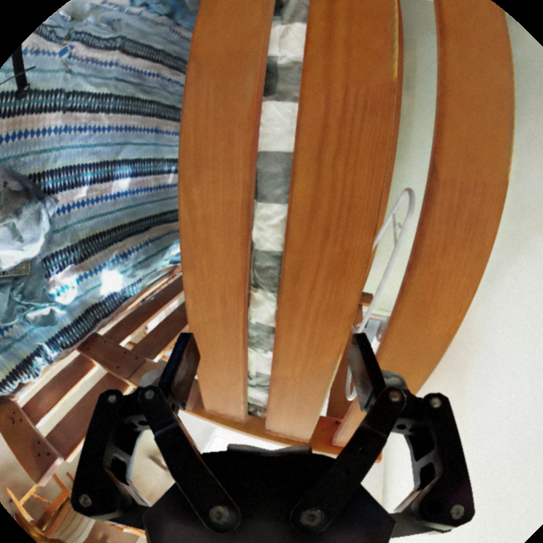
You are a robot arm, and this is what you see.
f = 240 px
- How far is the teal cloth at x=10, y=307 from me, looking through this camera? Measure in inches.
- roughly 18.6 in
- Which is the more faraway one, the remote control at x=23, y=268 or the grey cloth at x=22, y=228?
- the remote control
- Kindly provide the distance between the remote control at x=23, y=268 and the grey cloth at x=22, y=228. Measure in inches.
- roughly 7.7 in
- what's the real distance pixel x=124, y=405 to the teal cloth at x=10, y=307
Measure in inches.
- roughly 35.3 in
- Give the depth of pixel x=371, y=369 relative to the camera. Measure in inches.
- roughly 3.8 in
